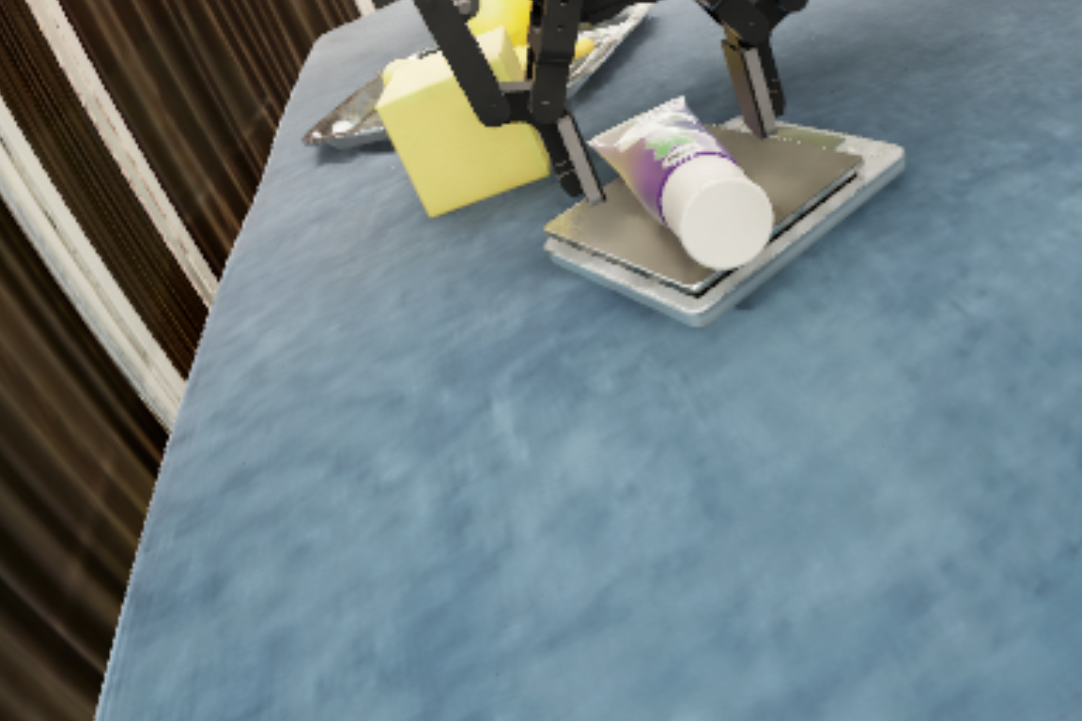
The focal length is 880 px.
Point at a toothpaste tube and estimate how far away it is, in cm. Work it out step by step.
Pixel: (674, 139)
Endpoints: (629, 188), (702, 124)
Span in pixels = sqrt((702 - 629)^2 + (188 - 124)^2) = 97 px
True span: about 3.8 cm
Depth = focal length * true span / span in pixels = 880 * 3.8 / 97 = 34.5 cm
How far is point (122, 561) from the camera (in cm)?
44.6
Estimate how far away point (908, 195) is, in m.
0.322
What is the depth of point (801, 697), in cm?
17.9
